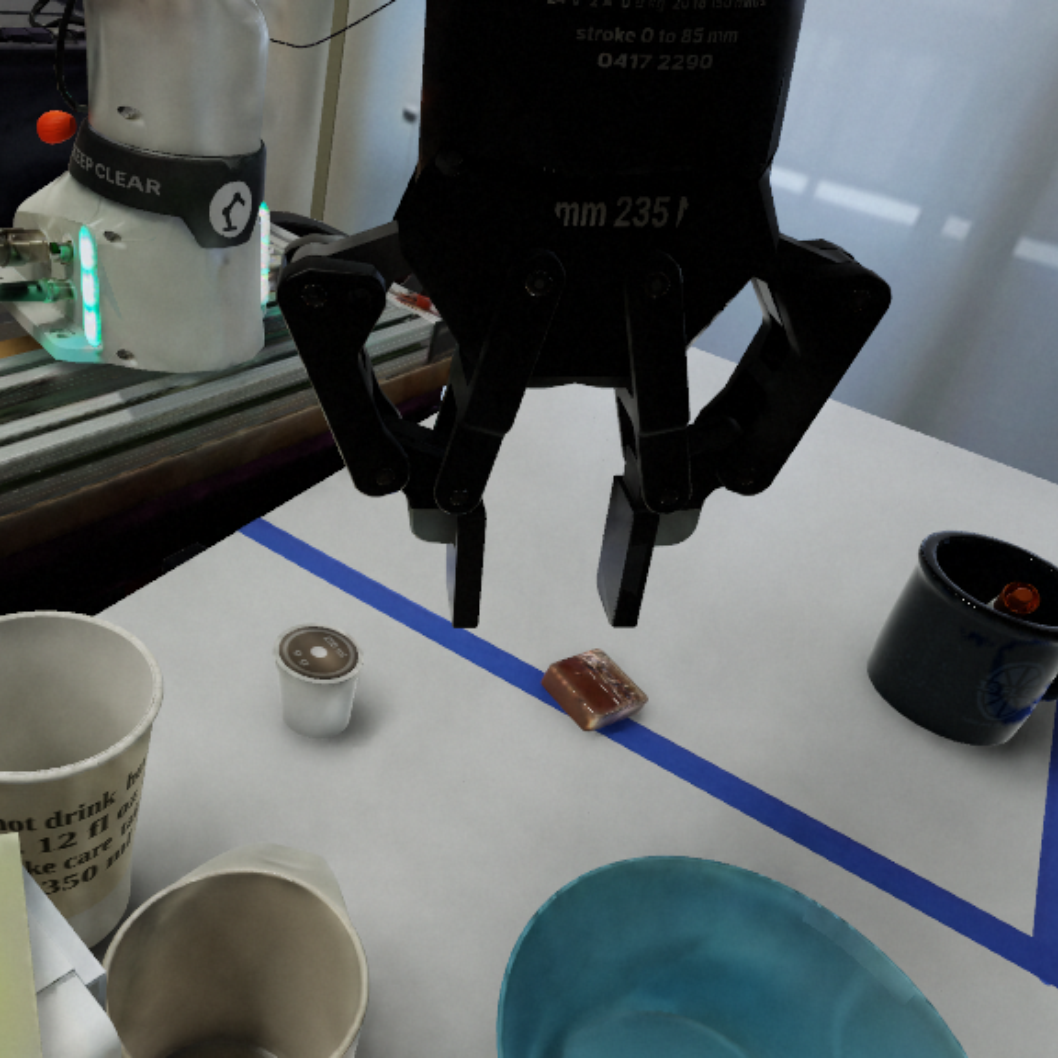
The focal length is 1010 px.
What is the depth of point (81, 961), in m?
0.258
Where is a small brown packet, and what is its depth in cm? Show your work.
Pixel: (581, 678)
Opposite edges: (564, 659), (620, 719)
Size in the image = sqrt((620 - 564)^2 + (719 - 659)^2) = 82 px
Physical size: about 4.7 cm
Depth = focal length * physical size / size in the image = 1010 * 4.7 / 82 = 57.9 cm
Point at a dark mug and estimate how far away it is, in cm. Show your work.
Pixel: (972, 691)
Opposite edges: (944, 738), (1035, 554)
Size in the image = sqrt((1035 - 944)^2 + (738 - 554)^2) = 205 px
Physical size: about 13.0 cm
Depth = focal length * physical size / size in the image = 1010 * 13.0 / 205 = 64.0 cm
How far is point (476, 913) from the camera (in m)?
0.454
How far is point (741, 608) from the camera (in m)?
0.693
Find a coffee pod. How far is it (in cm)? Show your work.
Pixel: (320, 675)
Opposite edges: (318, 623), (318, 737)
Size in the image = 737 - 623 = 114 px
Physical size: about 5.9 cm
Depth = focal length * physical size / size in the image = 1010 * 5.9 / 114 = 52.3 cm
